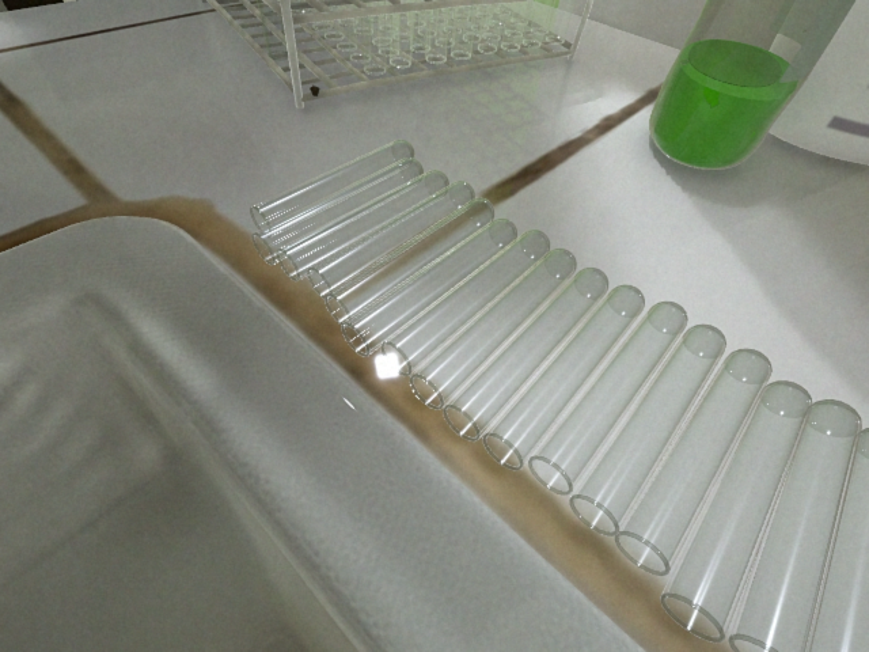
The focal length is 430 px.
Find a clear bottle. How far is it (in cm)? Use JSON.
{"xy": [728, 95], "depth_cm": 17.2}
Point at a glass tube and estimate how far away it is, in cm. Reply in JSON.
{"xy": [535, 424], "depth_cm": 10.2}
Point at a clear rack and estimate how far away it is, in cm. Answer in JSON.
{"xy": [424, 30], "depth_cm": 23.2}
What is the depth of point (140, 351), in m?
0.12
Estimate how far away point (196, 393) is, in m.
0.11
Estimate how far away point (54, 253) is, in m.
0.13
